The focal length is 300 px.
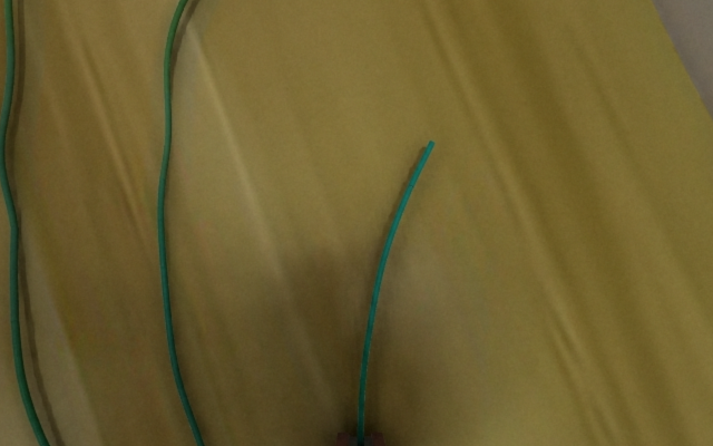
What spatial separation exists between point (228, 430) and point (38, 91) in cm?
16.2

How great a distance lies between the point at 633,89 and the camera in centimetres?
13.2

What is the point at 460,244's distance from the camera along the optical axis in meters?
0.124

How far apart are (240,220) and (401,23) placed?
0.107 m

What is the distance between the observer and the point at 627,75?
13.2 centimetres

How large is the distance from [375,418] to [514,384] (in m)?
0.056

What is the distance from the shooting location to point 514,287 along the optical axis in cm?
12.2

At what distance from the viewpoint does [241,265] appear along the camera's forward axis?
12.1cm

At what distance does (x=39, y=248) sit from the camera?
0.121 metres

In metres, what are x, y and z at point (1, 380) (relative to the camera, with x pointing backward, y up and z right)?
(-0.115, -0.064, -0.143)

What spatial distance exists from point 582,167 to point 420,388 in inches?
4.37

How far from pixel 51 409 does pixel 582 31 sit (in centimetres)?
26.7

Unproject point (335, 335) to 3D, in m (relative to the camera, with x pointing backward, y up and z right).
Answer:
(-0.119, -0.045, -0.008)

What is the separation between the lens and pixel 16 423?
0.113 m

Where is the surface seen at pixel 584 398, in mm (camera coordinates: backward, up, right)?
(-117, -69, 89)

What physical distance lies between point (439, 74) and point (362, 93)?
0.033 m

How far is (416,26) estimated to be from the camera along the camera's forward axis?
134 millimetres

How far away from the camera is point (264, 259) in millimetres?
122
